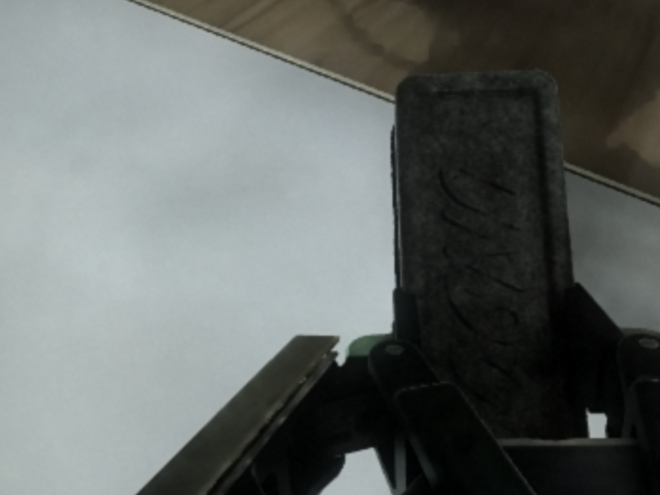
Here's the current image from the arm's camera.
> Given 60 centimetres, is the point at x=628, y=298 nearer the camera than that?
yes
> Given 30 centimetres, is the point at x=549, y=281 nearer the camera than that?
yes
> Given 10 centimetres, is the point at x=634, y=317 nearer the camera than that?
no
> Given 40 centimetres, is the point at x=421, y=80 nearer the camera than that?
yes
